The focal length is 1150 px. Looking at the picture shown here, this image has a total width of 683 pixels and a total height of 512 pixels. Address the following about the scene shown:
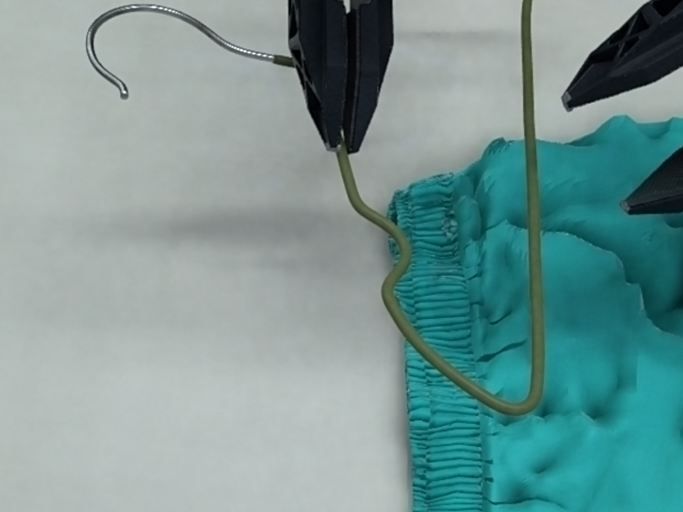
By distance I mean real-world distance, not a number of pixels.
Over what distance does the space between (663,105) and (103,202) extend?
0.960 ft

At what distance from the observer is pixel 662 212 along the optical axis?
1.431ft

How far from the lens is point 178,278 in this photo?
0.560 m

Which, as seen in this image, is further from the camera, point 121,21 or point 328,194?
point 121,21

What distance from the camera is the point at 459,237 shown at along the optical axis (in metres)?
0.554

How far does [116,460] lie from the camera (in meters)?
0.522

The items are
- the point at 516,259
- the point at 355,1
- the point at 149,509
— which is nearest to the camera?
the point at 355,1

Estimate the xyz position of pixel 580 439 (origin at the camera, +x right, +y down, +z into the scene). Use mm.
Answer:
(103, 79, 501)

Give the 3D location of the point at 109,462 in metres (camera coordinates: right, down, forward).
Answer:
(-0.105, 0.094, 0.521)

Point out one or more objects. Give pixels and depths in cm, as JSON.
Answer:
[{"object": "olive hanger", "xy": [521, 407], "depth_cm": 35.3}]

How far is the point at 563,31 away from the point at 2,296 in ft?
1.061

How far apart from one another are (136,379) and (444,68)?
229 millimetres

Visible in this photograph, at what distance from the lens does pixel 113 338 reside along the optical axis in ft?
1.793

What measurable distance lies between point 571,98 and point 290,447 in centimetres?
21.2

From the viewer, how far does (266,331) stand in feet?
1.799

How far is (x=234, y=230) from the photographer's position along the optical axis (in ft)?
1.872

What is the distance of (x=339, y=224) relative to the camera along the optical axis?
0.572 metres

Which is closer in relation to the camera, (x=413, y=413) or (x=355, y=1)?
(x=355, y=1)
